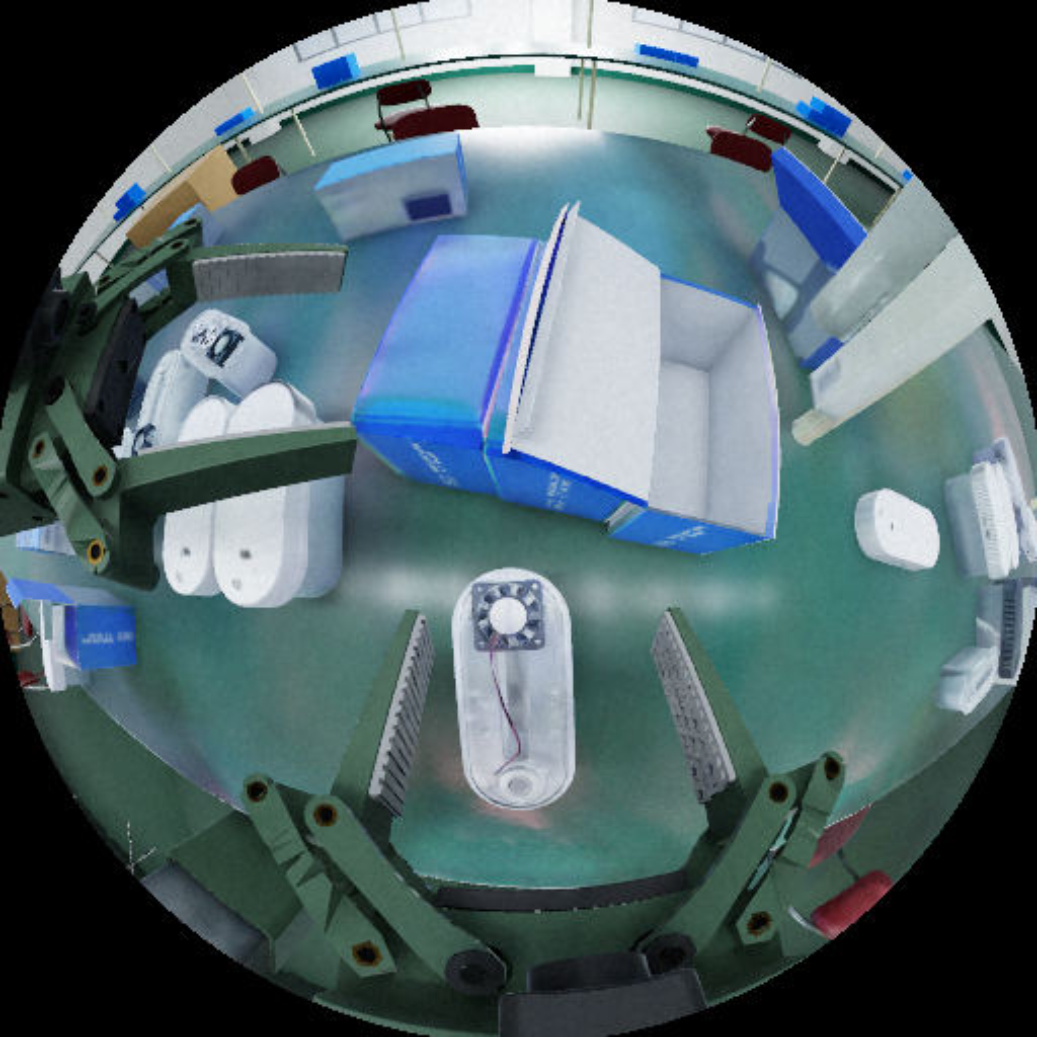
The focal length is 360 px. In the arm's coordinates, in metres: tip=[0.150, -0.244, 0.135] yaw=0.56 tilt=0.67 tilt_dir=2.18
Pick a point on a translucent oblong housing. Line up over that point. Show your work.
Translucent oblong housing: pixel (537, 626)
Going straight down, the gripper lands at: (540, 604)
Offset right in the image ≈ -0.001 m
Offset up in the image ≈ -0.013 m
Image right, in the arm's axes = (cos(yaw), sin(yaw)) = (cos(0.56), sin(0.56)) = (0.847, 0.531)
Image up, in the arm's axes = (-sin(yaw), cos(yaw)) = (-0.531, 0.847)
Move = offset right * image right + offset up * image up = -0.001 * (0.847, 0.531) + (-0.013) * (-0.531, 0.847) = (0.006, -0.012) m
Target = tip + move = (0.150, -0.244) + (0.006, -0.012) = (0.156, -0.256) m
Length of the move = sqrt(0.006^2 + (-0.012)^2) = 0.013 m
Lined up before moving (within 0.02 m)? 0.013 < 0.02, so yes
